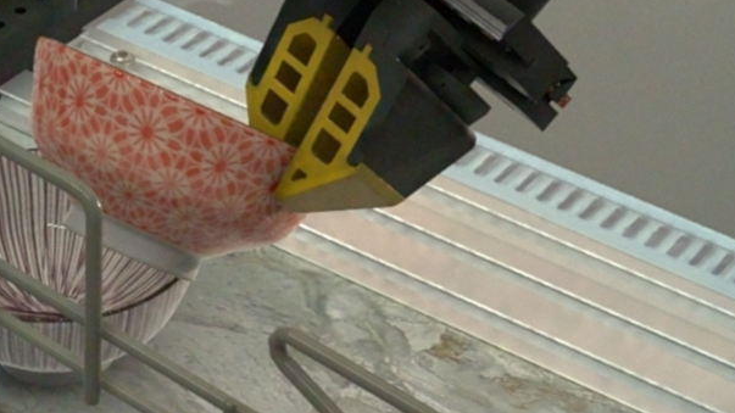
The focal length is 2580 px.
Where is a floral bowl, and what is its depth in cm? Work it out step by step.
Pixel: (177, 161)
Edge pixels: (29, 121), (288, 235)
Span in pixels = √((288 − 29)² + (235 − 121)²) = 283 px
Physical span ≈ 9.7 cm
Distance = focal length × physical span / span in pixels = 2580 × 9.7 / 283 = 88.4 cm
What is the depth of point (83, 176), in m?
0.87
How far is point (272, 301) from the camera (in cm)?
106.9
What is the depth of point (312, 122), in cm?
87.2
